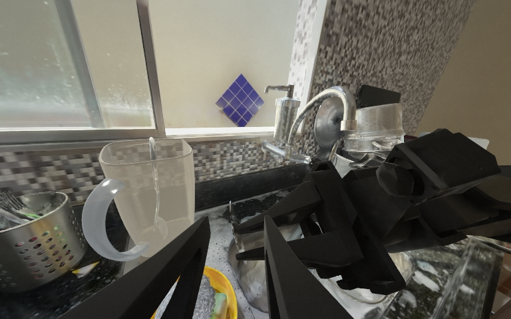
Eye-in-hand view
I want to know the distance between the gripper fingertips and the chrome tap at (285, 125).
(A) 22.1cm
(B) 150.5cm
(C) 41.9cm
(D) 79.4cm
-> C
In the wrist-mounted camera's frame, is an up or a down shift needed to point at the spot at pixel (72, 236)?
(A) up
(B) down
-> B
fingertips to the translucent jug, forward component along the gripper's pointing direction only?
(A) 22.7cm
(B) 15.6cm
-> B
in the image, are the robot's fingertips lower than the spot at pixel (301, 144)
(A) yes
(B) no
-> A
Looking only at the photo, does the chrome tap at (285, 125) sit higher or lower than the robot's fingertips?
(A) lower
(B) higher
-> B
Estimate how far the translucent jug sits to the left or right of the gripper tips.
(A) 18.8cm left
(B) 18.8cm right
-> A
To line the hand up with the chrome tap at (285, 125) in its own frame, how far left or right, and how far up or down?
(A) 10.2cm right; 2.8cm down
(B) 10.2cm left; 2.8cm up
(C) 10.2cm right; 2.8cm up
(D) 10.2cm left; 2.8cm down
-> A
